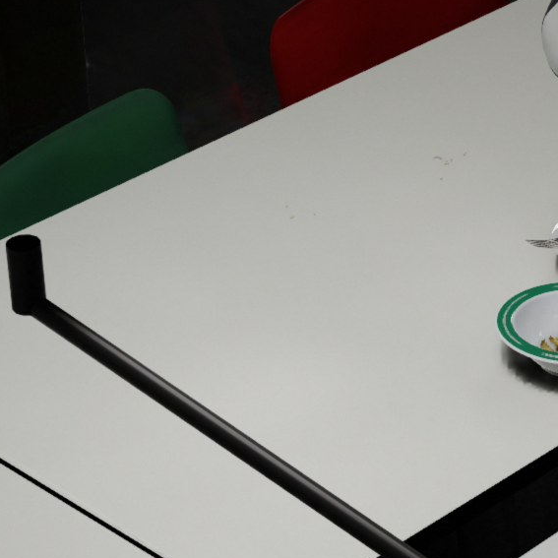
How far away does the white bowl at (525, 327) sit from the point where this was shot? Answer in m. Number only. 2.8
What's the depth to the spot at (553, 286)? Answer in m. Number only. 2.9
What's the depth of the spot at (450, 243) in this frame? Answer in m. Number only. 3.1
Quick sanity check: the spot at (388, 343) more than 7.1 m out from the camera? no
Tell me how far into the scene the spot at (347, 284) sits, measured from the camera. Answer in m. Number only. 3.0
